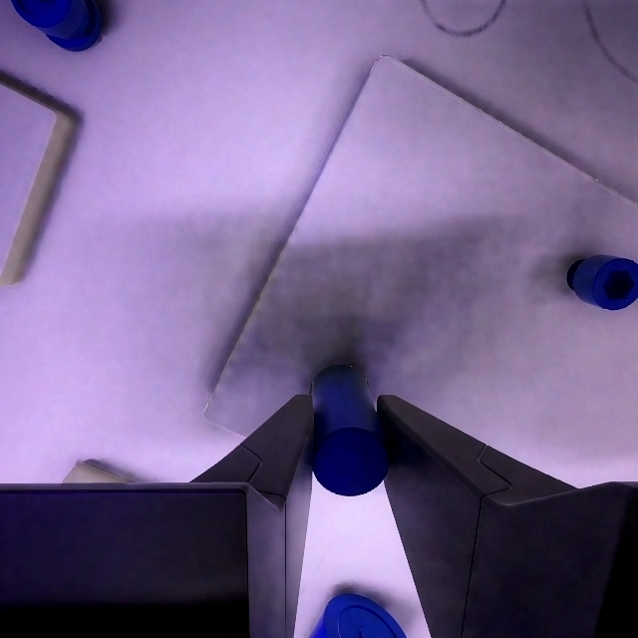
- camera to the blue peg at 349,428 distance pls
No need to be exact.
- 9 cm
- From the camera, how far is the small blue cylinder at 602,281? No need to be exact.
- 11 cm
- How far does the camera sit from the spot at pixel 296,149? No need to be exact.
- 12 cm
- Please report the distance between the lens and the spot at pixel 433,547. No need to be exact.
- 7 cm
